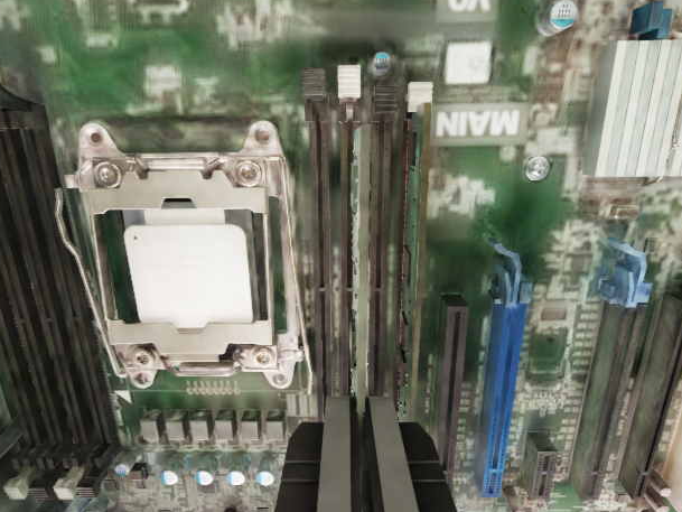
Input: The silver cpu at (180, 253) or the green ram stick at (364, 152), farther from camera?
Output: silver cpu
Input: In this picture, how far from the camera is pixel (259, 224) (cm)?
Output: 13.6
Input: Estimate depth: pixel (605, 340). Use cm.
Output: 14.6
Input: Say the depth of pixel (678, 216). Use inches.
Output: 5.4
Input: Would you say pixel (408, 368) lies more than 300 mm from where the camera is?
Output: no
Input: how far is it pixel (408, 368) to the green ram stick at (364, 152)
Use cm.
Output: 8.4
